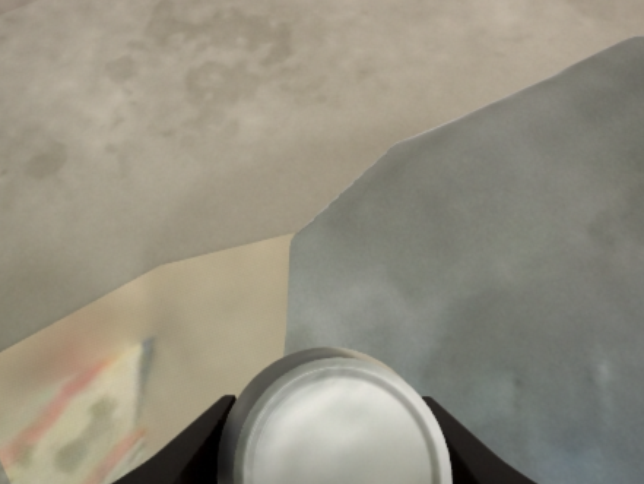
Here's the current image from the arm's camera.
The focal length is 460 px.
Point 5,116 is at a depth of 536 millimetres.
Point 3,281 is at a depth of 456 millimetres.
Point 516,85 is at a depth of 540 millimetres.
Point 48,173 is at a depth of 504 millimetres.
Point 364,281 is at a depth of 213 millimetres.
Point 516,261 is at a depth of 185 millimetres.
